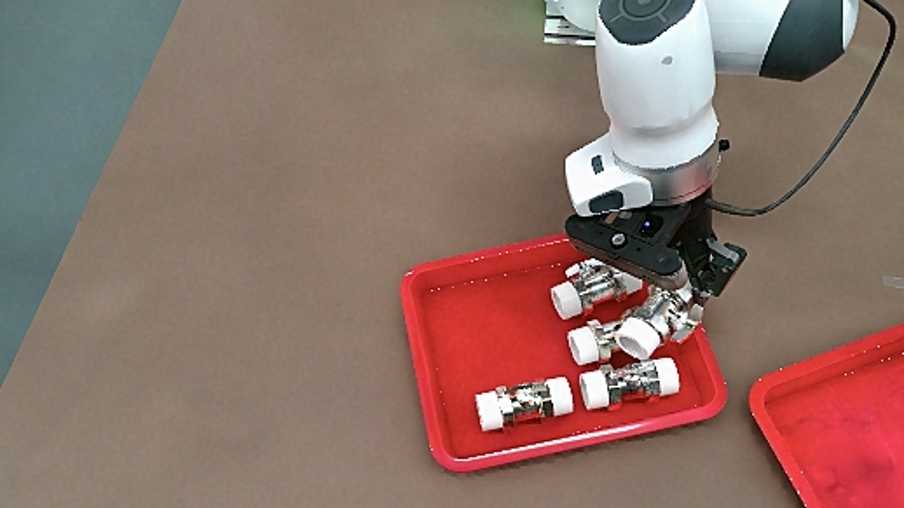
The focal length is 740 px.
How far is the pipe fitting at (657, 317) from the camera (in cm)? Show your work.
Actual size ~ 8.8 cm
Endpoints: (616, 338), (692, 300)
Size in pixels = sqrt((692 - 616)**2 + (338 - 300)**2) = 85 px
Distance from the camera = focal length * actual size / size in pixels = 740 * 8.8 / 85 = 76.6 cm
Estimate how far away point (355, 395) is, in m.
0.876
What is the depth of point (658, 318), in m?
0.750
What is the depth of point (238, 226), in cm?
100.0
